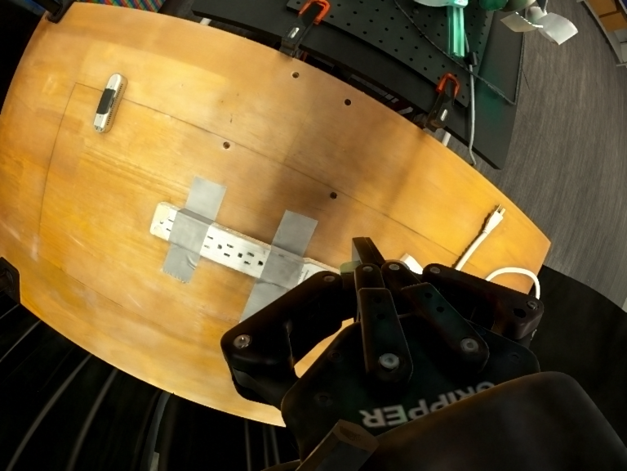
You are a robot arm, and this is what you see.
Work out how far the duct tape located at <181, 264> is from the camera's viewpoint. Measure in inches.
Roughly 13.9 inches
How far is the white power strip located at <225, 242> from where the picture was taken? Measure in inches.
Roughly 13.0 inches
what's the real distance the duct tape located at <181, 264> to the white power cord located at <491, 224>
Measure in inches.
Roughly 19.6 inches
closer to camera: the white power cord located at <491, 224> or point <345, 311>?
Point <345, 311>
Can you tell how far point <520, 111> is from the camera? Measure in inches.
Roughly 45.8 inches
